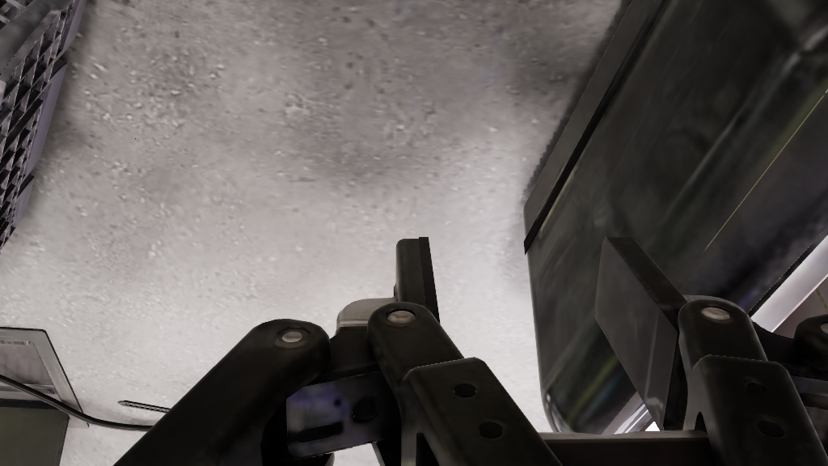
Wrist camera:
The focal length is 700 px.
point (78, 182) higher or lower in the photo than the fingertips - higher
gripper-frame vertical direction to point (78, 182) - down
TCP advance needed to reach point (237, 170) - 28.4 cm
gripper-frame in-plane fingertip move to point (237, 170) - 12.6 cm left and 5.9 cm down
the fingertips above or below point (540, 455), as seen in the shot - above
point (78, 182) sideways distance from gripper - 23.3 cm left
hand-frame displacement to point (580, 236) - 6.2 cm right, 5.4 cm down and 15.3 cm forward
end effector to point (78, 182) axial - 29.7 cm
